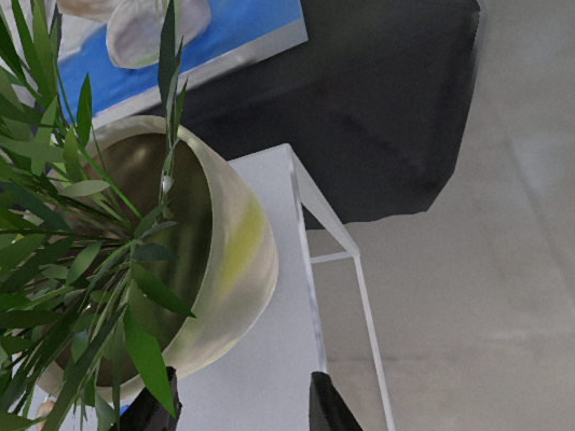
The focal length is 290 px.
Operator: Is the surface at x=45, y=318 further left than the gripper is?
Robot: yes
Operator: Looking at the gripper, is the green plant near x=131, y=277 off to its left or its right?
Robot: left
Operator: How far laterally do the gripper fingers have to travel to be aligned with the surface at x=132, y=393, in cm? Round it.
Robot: 6cm to the left
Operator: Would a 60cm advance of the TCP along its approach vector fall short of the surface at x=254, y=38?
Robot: no
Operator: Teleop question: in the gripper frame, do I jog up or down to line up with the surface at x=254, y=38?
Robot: up
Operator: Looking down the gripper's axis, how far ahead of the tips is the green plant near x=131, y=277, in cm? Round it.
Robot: 1cm
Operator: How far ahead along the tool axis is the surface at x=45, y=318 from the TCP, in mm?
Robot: 21mm
